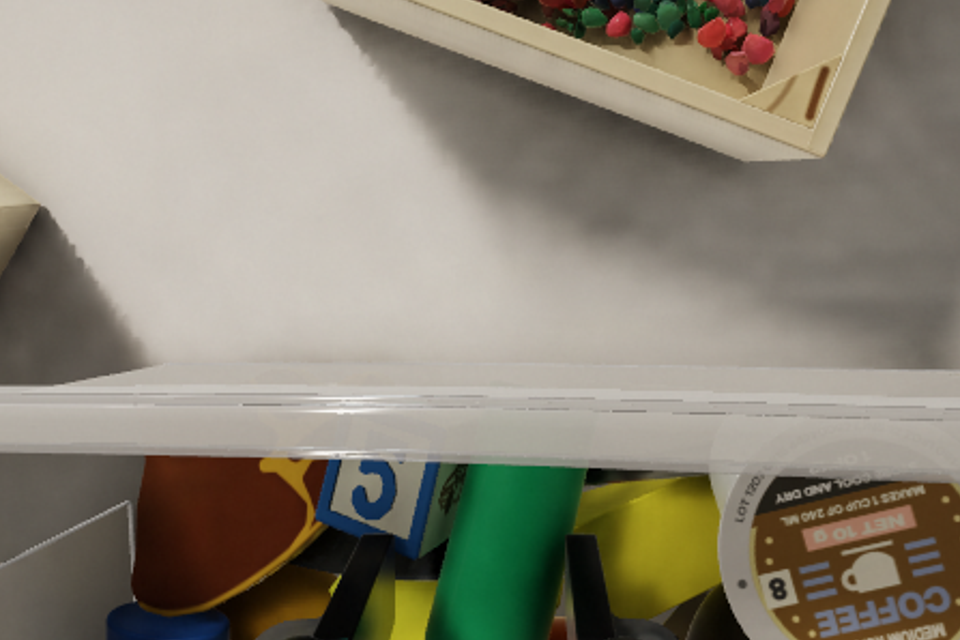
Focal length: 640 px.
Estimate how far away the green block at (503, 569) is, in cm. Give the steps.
Actual size ≈ 2.8 cm
Opposite edges: (444, 556), (562, 582)
Apparent size = sqrt((562 - 444)^2 + (582 - 556)^2) = 121 px
Depth = focal length * actual size / apparent size = 640 * 2.8 / 121 = 14.8 cm
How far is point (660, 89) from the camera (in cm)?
12.2
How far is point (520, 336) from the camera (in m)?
0.192
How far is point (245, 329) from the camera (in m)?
0.200
